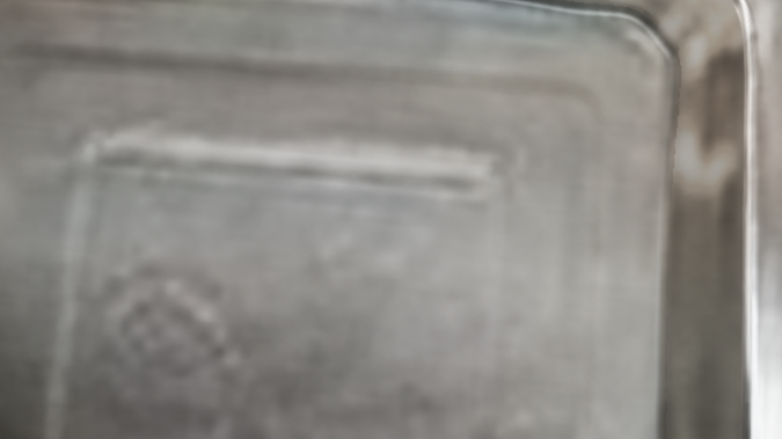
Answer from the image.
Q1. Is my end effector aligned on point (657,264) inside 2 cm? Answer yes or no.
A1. No.

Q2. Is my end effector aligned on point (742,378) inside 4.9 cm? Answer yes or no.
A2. No.

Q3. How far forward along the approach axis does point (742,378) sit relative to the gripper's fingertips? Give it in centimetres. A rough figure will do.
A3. 6 cm.

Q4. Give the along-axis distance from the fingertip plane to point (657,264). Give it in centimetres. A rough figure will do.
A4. 8 cm.

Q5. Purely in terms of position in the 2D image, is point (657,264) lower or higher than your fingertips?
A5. Higher.

